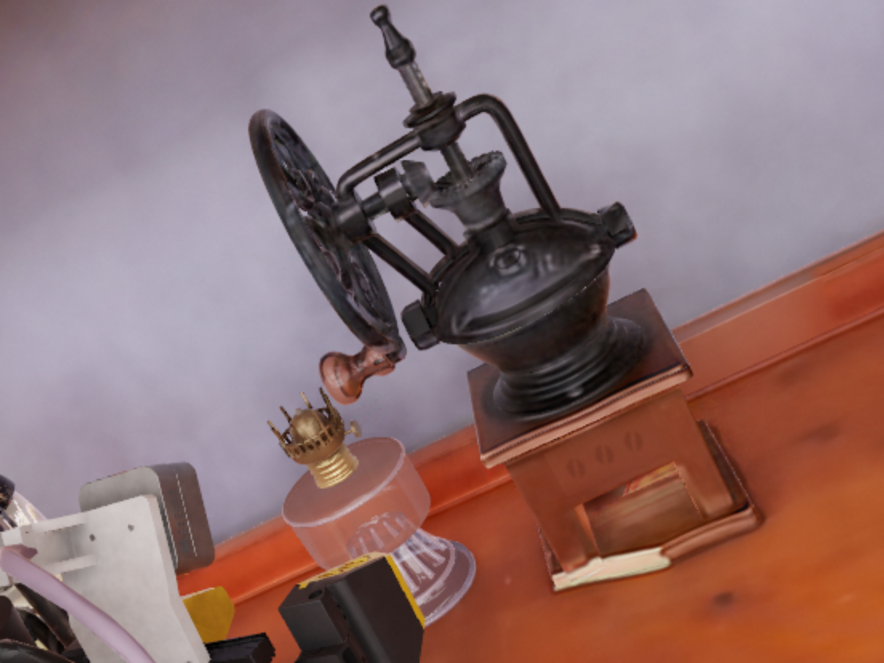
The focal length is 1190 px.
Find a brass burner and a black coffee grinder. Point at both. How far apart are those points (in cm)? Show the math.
Brass burner: at (333, 454), depth ≈ 56.3 cm
Black coffee grinder: at (590, 455), depth ≈ 50.0 cm
Gap in the image plane ≈ 10.6 cm
Depth gap = 56.3 - 50.0 = 6.3 cm
Straight-line distance = √(gap in the image plane² + depth gap²) = √(10.6² + 6.3²) = 12.3 cm
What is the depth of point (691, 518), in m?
0.518
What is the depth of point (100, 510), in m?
0.434
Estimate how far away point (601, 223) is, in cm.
48.4
